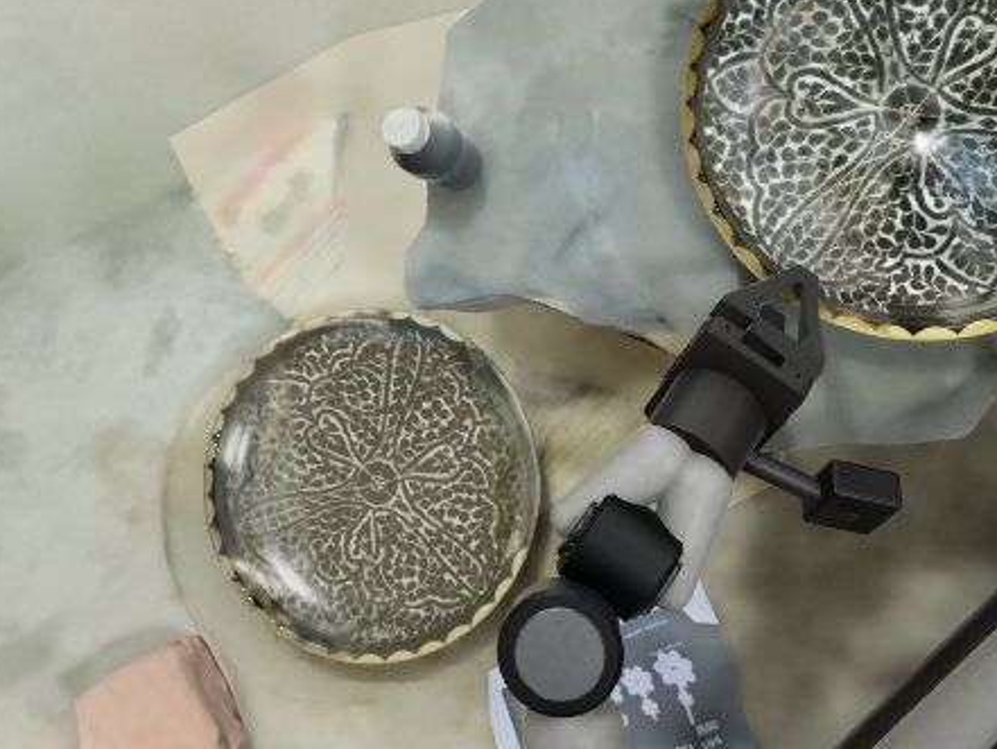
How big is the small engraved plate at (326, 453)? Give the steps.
Actual size: about 28.2 cm
Edges: (371, 308), (371, 665)
Size in the image = 665 - 308 = 357 px
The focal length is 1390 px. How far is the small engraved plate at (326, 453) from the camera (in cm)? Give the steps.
Depth = focal length * actual size / size in the image = 1390 * 28.2 / 357 = 109.8 cm
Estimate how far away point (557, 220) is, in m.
0.93
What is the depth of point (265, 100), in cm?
124.1
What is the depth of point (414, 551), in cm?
112.8
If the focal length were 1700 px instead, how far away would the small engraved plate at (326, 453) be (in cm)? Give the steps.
Depth = focal length * actual size / size in the image = 1700 * 28.2 / 357 = 134.3 cm
